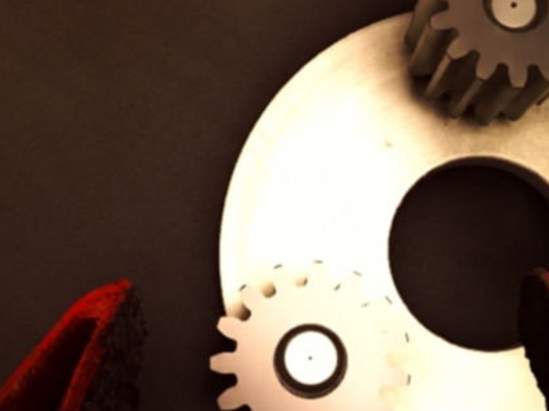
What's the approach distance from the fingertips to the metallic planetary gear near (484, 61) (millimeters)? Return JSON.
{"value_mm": 65}
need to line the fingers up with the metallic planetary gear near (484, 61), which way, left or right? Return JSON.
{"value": "right"}
